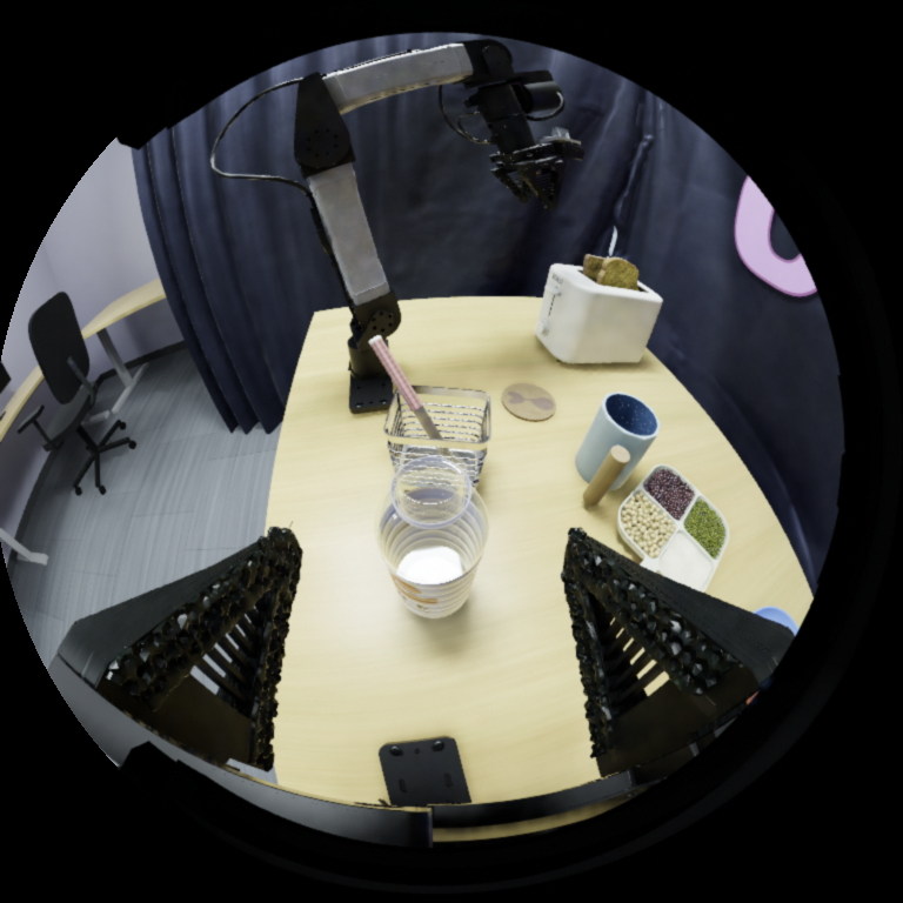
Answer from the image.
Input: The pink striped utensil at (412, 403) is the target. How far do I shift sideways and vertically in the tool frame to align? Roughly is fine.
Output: Left by 3cm, then down by 4cm.
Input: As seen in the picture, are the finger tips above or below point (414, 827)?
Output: Above.
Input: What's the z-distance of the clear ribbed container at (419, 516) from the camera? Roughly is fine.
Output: 15cm.
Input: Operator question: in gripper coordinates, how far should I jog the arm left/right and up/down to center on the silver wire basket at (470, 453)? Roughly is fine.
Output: Right by 4cm, then down by 12cm.
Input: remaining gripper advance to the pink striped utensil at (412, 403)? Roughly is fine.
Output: 25cm.
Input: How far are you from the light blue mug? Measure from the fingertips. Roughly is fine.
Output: 31cm.
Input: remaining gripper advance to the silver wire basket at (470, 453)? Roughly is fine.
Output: 30cm.
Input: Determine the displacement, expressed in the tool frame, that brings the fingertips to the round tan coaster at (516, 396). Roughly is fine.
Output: Right by 13cm, then down by 8cm, then forward by 41cm.
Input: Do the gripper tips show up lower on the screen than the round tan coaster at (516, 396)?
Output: Yes.
